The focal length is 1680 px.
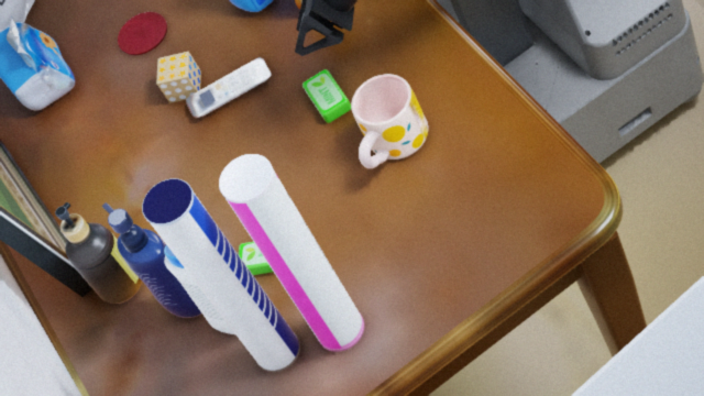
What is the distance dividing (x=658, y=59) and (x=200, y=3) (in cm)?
88.8

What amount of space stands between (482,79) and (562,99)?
0.613m

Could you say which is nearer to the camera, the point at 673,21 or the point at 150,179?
the point at 150,179

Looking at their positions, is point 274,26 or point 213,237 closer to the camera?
point 213,237

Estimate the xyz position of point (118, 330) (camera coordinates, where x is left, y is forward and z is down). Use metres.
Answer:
(0.351, 2.531, 0.199)

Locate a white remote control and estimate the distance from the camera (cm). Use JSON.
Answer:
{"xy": [211, 94], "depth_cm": 271.1}

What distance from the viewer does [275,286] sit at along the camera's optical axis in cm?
248.4

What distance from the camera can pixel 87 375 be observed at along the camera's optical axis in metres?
2.503

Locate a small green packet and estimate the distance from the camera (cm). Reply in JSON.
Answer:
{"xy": [334, 107], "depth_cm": 260.7}

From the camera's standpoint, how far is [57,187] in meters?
2.729

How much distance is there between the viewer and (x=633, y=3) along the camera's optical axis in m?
3.074

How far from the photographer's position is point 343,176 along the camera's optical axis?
255.7 cm

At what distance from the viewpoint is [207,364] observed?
2446 mm

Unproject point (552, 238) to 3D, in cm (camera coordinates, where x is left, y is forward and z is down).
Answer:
(-28.3, 237.9, 5.7)

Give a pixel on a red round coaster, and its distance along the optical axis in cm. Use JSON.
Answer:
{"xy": [134, 40], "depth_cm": 285.3}

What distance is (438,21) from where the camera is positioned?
266.8 centimetres

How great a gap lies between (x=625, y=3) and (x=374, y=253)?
885 millimetres

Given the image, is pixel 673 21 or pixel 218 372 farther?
pixel 673 21

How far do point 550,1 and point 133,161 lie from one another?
885mm

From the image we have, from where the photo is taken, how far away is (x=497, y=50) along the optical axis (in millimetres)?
3206
